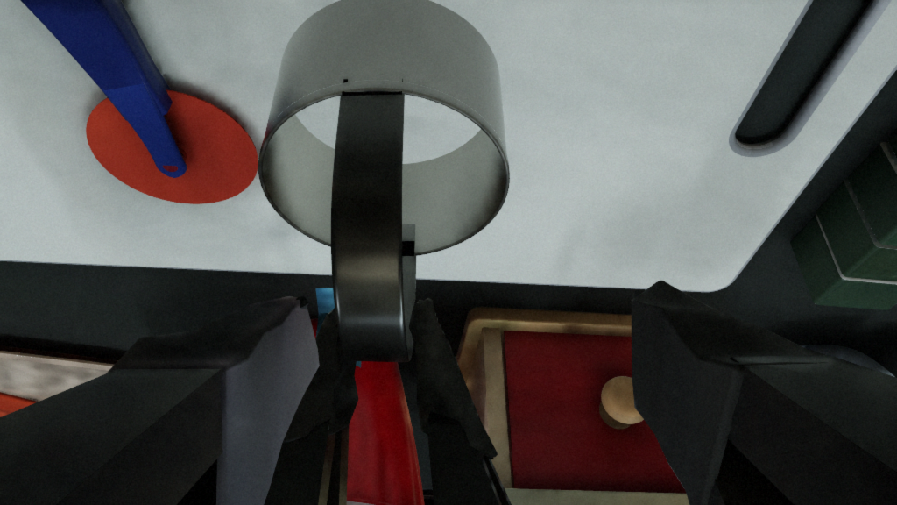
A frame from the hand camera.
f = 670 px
How big is the gap between the gripper tips and the blue handled utensil seen at (x=215, y=151)?
a: 64 millimeters b: 109 millimeters c: 183 millimeters d: 310 millimeters
Answer: c
Tell me whether the metal cylinder seen at (x=349, y=198) is left or right of the end effector.
a: left b: right
Answer: a
Which of point (x=575, y=215) and point (x=602, y=418) has the smaller distance to the fingertips?
a: point (x=602, y=418) b: point (x=575, y=215)
Answer: b
How far is point (x=697, y=179) laterally from where the fingertips are?
a: 100 millimeters to the left b: 100 millimeters to the right
Answer: b
